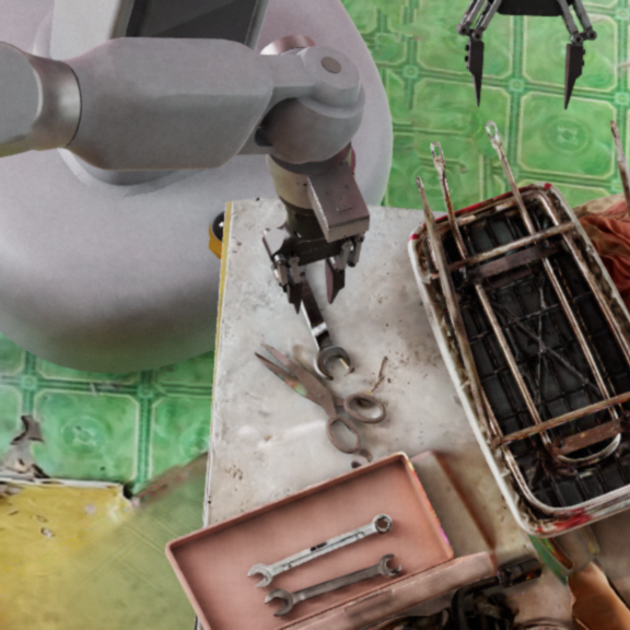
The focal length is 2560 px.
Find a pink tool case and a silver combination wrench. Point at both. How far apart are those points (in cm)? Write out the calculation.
Pink tool case: pixel (231, 540), depth ≈ 235.6 cm
Silver combination wrench: pixel (352, 536), depth ≈ 236.4 cm
Difference in the image plane ≈ 11.2 cm
Depth difference = 236.4 − 235.6 = 0.8 cm
Straight-line distance = √(difference in the image plane² + depth difference²) = √(11.2² + 0.8²) = 11.2 cm
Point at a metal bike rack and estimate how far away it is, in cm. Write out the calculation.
Location: (556, 322)
Edges: (506, 156), (590, 522)
Apparent span = √((590 − 506)² + (522 − 156)²) = 376 px
Actual span ≈ 36.5 cm
Distance = focal length × actual span / apparent span = 2560 × 36.5 / 376 = 248.5 cm
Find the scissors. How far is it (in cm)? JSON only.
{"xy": [319, 396], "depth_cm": 241.9}
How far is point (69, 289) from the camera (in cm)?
293.6
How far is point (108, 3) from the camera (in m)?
2.597
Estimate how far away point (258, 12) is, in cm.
281.9
